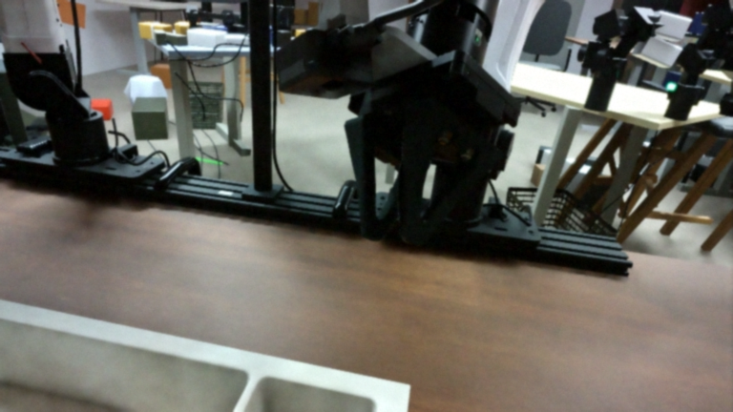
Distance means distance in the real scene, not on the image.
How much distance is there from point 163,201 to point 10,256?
0.16m

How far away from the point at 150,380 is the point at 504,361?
0.881 ft

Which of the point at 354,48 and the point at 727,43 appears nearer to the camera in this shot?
the point at 354,48

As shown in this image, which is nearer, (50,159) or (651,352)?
(651,352)

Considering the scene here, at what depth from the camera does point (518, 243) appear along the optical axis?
1.612 feet

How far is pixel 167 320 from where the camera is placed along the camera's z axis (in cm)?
36.9

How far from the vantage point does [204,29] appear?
6.276ft

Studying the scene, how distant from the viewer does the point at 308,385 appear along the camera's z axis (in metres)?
0.26

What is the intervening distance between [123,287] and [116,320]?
1.86 inches

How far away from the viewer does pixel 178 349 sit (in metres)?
0.28

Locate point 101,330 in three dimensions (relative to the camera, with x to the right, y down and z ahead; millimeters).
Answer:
(-175, 82, 283)

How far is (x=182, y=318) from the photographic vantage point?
0.37m

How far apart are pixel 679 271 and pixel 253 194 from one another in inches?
20.68

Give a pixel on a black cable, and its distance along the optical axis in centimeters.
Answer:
[274, 145], 53.5 centimeters

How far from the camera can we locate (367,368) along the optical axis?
340 mm

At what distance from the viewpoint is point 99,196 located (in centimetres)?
55.8

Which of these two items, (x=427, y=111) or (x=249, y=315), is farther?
(x=249, y=315)

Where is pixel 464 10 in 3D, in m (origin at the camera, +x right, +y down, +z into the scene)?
(0.064, -0.127, 0.279)
